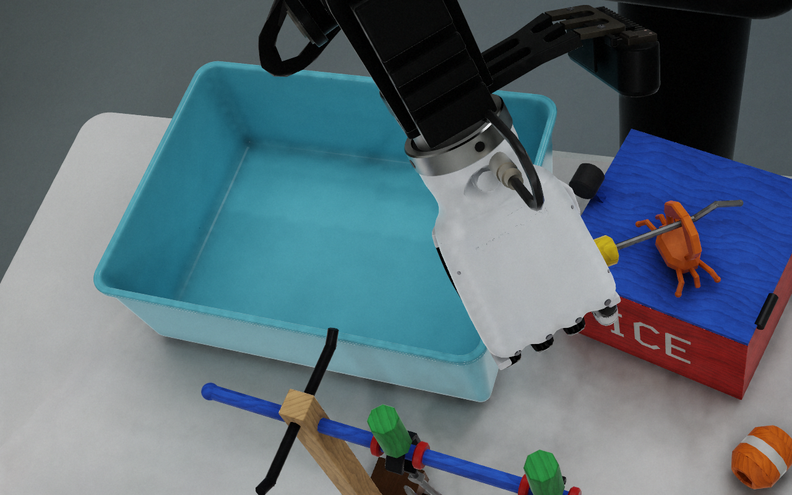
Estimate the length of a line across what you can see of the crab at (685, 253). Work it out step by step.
Actual size ≈ 5.9 cm
Edges: (665, 203), (698, 287)
Apparent size = √((698 − 665)² + (287 − 203)²) = 90 px
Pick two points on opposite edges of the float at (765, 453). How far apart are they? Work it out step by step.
Actual size ≈ 4.4 cm
Edges: (740, 481), (786, 432)
Apparent size = √((786 − 740)² + (481 − 432)²) = 67 px
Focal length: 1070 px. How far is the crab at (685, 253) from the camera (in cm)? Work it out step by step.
Depth = focal length × actual size ÷ apparent size = 1070 × 5.9 ÷ 90 = 70.1 cm
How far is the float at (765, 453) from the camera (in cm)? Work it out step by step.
Depth = focal length × actual size ÷ apparent size = 1070 × 4.4 ÷ 67 = 70.3 cm
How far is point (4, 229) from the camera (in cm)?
198.8
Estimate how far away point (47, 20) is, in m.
2.27
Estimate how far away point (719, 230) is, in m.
0.73
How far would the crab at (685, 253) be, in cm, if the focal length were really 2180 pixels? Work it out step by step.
Depth = focal length × actual size ÷ apparent size = 2180 × 5.9 ÷ 90 = 142.9 cm
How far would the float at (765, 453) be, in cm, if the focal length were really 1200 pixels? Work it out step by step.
Depth = focal length × actual size ÷ apparent size = 1200 × 4.4 ÷ 67 = 78.8 cm
